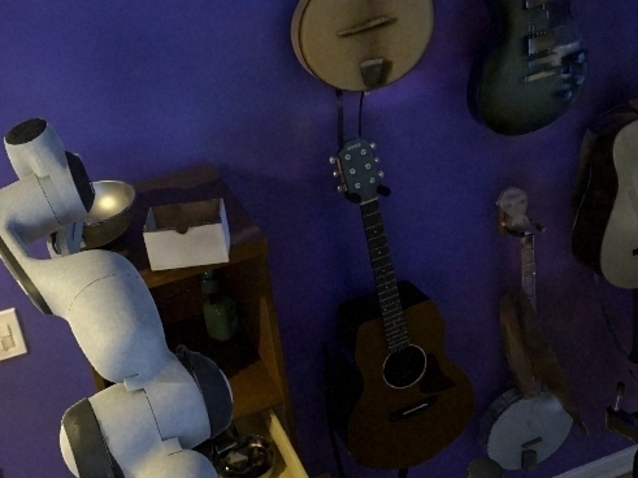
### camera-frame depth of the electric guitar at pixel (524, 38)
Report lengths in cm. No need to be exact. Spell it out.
One hundred seventy-eight centimetres

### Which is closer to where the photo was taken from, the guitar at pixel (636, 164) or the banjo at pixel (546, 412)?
The guitar

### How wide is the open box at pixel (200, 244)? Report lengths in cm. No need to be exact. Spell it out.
Fifteen centimetres

